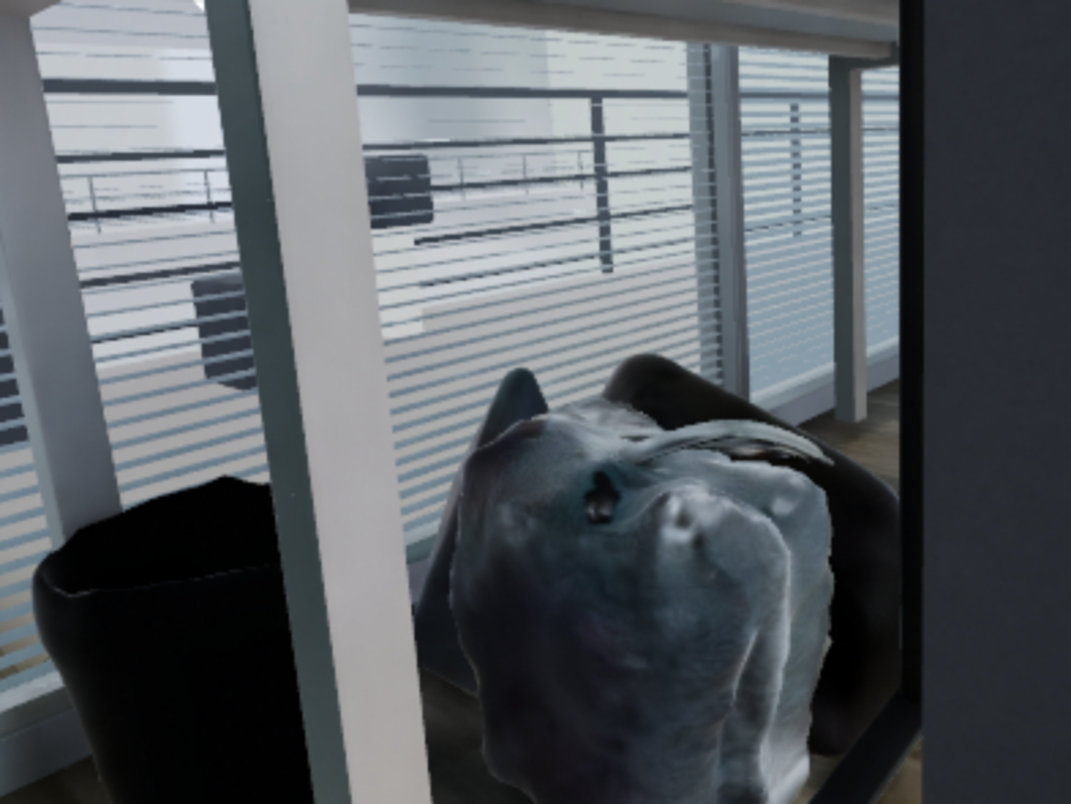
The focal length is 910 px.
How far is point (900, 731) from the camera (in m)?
0.76
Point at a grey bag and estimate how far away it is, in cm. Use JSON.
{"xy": [644, 595], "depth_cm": 60.7}
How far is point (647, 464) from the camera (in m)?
0.73
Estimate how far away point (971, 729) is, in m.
0.31
